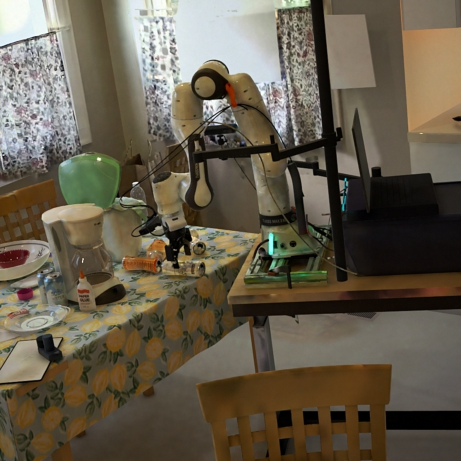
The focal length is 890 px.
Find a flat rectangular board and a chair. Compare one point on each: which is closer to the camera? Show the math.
Flat rectangular board: pixel (24, 362), depth ~ 271.2 cm
Chair: pixel (250, 400), depth ~ 196.0 cm
Depths: 196.0 < 271.2
Closer to the camera: chair
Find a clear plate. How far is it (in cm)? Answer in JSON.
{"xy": [51, 314], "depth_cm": 303.8}
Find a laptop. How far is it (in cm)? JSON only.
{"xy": [385, 199], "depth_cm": 287.0}
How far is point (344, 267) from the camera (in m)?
2.738
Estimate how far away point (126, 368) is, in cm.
293.0
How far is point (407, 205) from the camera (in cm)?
278.2
